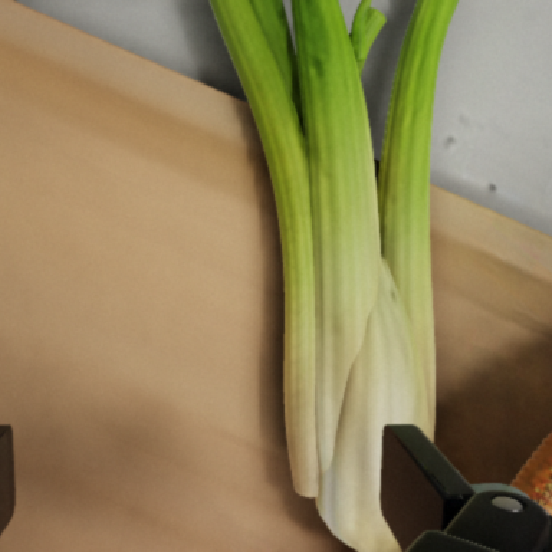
The approach-axis offset between the TCP and the green celery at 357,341 is nine centimetres.
The lateral shift required before the jaws line up with the green celery is six centimetres to the right.
The lateral offset of the surface at 55,544 from the gripper fingertips is six centimetres to the left.
Relative to where the jaws point in the wrist view, the surface at 55,544 is nine centimetres down.
The fingertips would draw even with the surface at 55,544 after a forward move of eleven centimetres.
To point right at the surface at 209,55, I need to shift one centimetre to the right and thirteen centimetres up.
